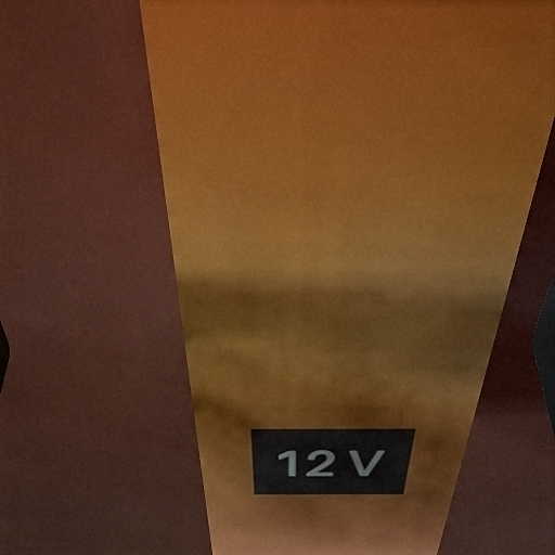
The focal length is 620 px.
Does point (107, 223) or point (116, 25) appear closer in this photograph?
point (116, 25)

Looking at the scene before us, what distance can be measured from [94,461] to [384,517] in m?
0.192

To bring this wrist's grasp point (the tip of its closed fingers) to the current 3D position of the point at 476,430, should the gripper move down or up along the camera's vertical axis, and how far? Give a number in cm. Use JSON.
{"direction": "down", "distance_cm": 6.2}

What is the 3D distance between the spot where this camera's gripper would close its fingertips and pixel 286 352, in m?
0.013

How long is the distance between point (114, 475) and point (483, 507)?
0.181 metres

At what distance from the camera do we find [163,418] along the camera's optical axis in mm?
268

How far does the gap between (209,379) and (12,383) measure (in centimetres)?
18.1

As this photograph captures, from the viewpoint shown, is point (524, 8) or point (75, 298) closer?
point (524, 8)

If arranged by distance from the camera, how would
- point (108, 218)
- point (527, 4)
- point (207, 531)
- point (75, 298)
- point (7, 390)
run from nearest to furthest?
point (527, 4) < point (108, 218) < point (75, 298) < point (7, 390) < point (207, 531)

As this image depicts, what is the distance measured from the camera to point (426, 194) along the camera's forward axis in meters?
0.084

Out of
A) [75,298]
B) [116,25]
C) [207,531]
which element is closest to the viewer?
[116,25]

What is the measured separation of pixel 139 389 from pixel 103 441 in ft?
0.129

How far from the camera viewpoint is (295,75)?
7.4 centimetres

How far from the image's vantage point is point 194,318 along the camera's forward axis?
0.097m

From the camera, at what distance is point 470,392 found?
107mm

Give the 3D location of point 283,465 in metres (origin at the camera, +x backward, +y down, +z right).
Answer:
(-0.119, 0.036, 0.001)

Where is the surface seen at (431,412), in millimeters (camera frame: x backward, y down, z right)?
(-110, 24, 27)

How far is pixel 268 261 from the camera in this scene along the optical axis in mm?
91

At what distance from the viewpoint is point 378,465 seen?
119 millimetres

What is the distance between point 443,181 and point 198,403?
5.7cm

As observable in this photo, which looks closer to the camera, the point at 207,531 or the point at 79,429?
the point at 79,429

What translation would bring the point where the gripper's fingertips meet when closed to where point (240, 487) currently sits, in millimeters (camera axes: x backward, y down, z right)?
(-32, 37, -6)

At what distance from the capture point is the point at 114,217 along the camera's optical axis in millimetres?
208

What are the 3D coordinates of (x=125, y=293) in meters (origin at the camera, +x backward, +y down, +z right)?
(-0.227, 0.006, -0.056)

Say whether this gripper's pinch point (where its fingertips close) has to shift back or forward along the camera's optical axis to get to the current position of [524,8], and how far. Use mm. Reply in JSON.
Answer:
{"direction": "back", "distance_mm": 21}

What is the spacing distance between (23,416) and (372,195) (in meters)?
0.232

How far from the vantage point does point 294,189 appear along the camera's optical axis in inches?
3.29
